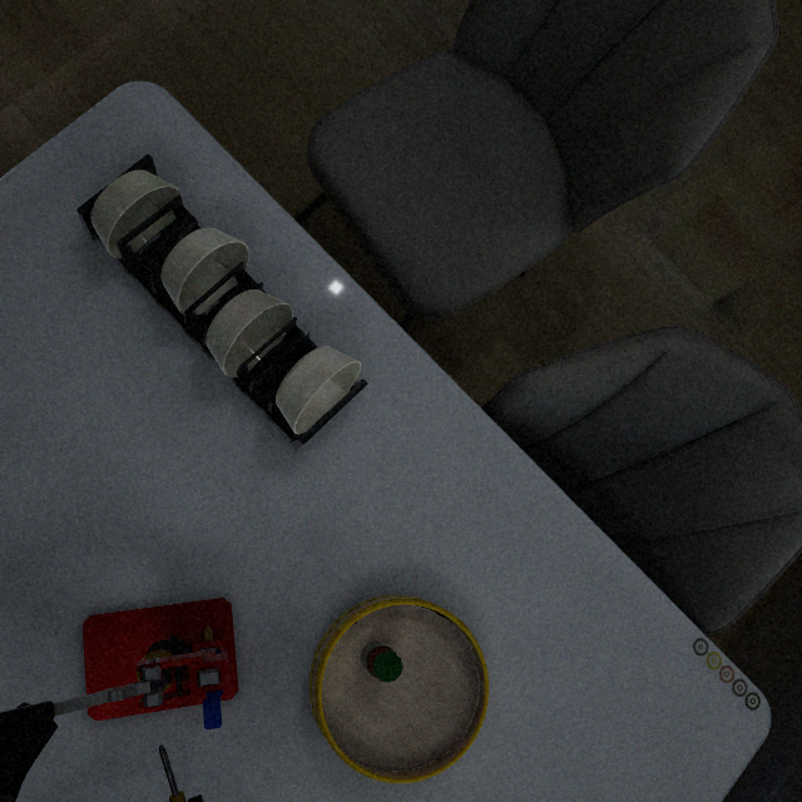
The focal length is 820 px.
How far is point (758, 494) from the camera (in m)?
1.11
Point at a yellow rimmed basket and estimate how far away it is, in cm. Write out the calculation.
Pixel: (316, 692)
Edges: (398, 595), (398, 783)
Apparent span = 783 - 595 = 188 px
Physical span: about 21.7 cm
Distance from the camera = focal length * physical span / apparent span = 820 * 21.7 / 188 = 94.6 cm
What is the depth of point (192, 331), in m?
1.02
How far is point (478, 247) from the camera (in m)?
1.45
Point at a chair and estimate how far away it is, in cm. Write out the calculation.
Pixel: (471, 114)
Edges: (468, 6), (602, 216)
Apparent span = sqrt((602 - 468)^2 + (216 - 6)^2) = 249 px
Physical span: about 42.7 cm
Distance from the camera = focal length * physical span / apparent span = 820 * 42.7 / 249 = 140.6 cm
